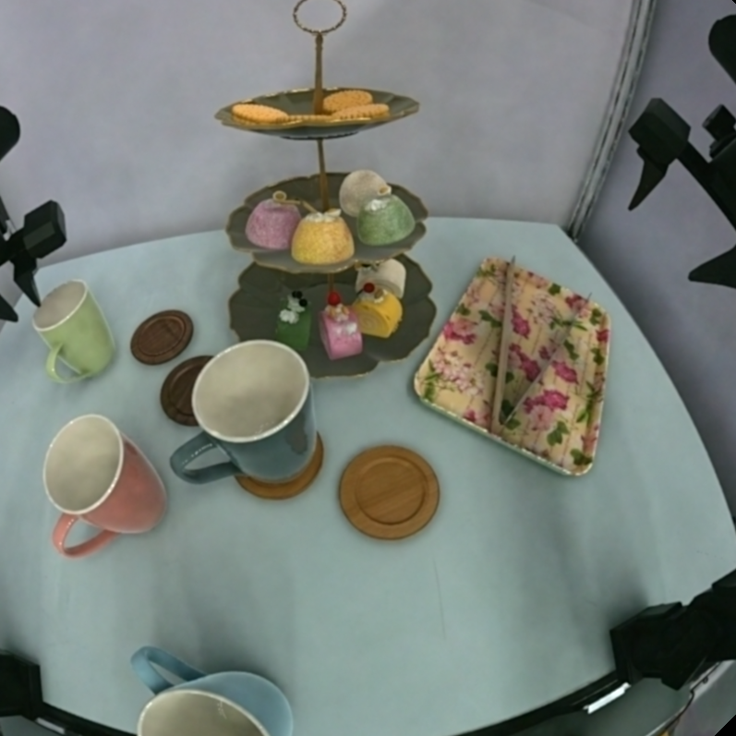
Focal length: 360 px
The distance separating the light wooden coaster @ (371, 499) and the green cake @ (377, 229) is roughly 0.241 m.
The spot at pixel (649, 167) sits 0.180 m from the camera.
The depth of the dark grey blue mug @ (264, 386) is 0.296 m.
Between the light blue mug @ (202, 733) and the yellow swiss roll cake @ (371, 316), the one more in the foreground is the light blue mug.
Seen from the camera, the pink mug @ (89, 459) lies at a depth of 0.246 m.
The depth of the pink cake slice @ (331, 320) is 0.364 m.
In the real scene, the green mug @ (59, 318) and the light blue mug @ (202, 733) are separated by 0.468 m, point to point.
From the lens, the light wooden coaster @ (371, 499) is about 0.304 m away.
